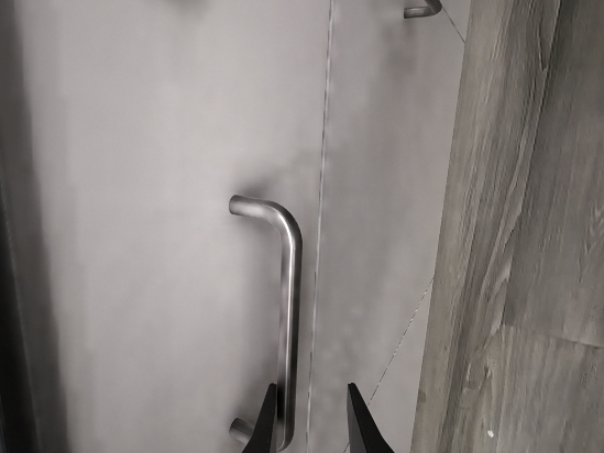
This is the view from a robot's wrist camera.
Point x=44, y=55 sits 7.9 cm from the camera.
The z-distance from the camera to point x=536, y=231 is 75.9 cm.
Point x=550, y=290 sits 77.2 cm from the camera.
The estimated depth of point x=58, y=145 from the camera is 8.5 cm.
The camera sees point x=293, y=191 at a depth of 18.9 cm.
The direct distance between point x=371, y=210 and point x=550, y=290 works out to 63.8 cm.
